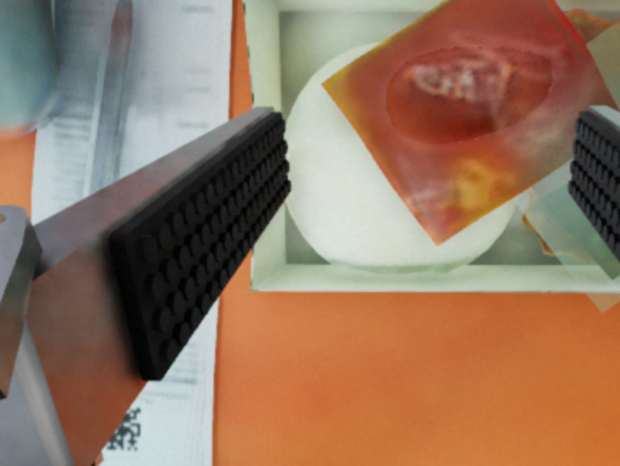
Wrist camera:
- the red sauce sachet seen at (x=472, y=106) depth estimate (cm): 16.5
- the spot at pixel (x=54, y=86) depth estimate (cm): 23.3
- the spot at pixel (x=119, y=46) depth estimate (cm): 22.6
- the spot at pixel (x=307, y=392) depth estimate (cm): 23.8
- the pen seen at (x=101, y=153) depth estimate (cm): 23.2
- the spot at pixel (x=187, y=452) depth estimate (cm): 24.8
